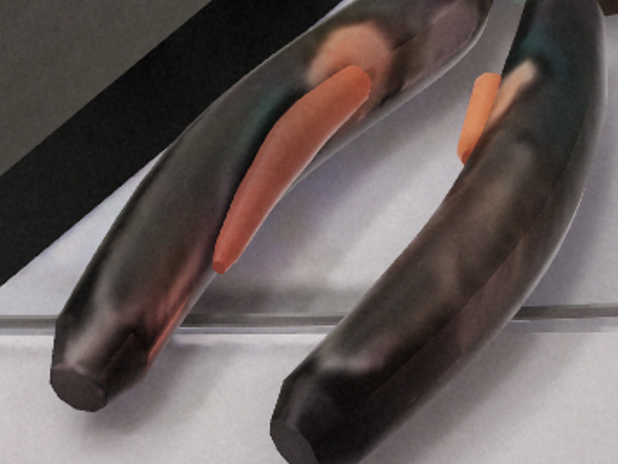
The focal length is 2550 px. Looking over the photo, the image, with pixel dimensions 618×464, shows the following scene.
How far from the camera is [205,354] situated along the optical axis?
345 mm

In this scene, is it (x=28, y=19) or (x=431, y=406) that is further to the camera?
(x=28, y=19)

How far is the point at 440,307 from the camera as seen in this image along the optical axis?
0.323m

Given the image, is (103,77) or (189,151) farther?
(103,77)

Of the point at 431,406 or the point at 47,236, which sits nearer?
the point at 431,406

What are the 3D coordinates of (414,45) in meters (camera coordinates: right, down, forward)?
(0.015, -0.027, 0.372)

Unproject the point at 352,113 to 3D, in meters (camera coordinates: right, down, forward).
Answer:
(0.006, -0.017, 0.366)

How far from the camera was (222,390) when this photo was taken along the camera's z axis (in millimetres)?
340

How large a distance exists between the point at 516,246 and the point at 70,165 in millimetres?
838

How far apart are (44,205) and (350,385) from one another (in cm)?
83.4

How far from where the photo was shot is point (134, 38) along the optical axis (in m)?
0.407

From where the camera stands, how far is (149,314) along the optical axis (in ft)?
1.097

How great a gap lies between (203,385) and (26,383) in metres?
0.024

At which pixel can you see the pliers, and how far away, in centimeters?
[393, 33], 37.0 centimeters

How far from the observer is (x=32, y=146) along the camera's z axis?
15.69 inches

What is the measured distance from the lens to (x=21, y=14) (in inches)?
15.12

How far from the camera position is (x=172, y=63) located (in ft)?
3.965

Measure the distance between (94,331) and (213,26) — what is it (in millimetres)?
904
